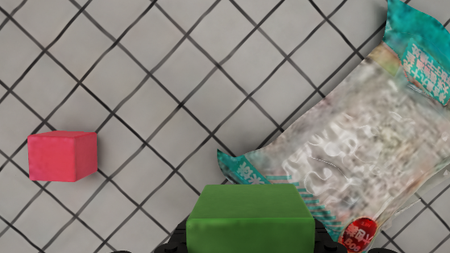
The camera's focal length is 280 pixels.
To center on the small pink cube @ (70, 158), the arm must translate left.
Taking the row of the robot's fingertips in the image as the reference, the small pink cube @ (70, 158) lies above it.
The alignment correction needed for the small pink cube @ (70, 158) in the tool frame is 0.138 metres to the left and 0.024 metres up.
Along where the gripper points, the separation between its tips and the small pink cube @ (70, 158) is 0.076 metres.
